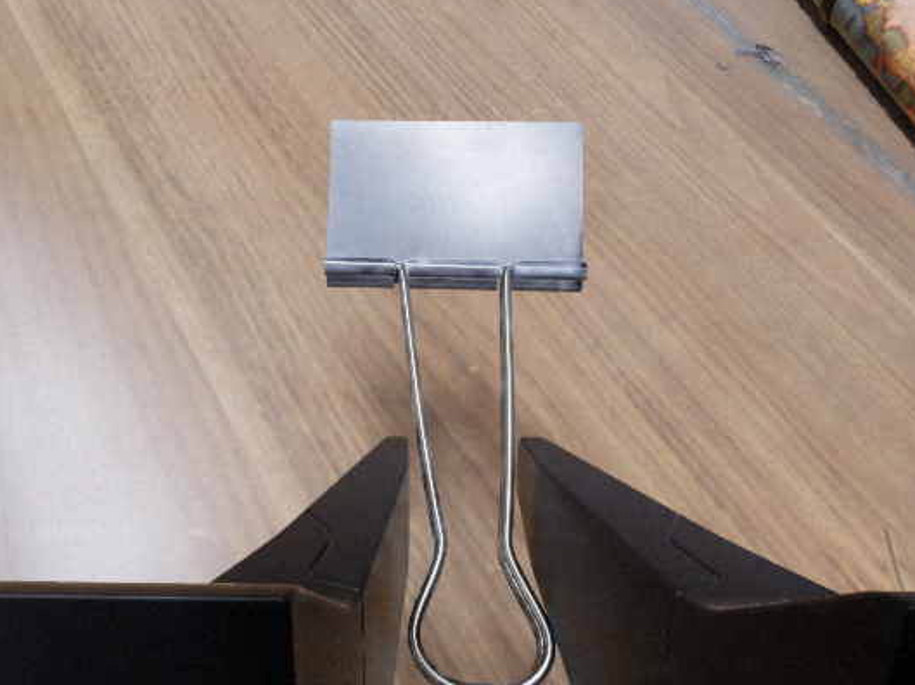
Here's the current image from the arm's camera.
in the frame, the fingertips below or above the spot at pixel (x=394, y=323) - below
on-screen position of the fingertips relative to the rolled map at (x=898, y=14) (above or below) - below
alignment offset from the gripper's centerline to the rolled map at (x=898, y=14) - 26.0 cm to the right, 12.2 cm up
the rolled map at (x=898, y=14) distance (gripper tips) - 39.8 cm
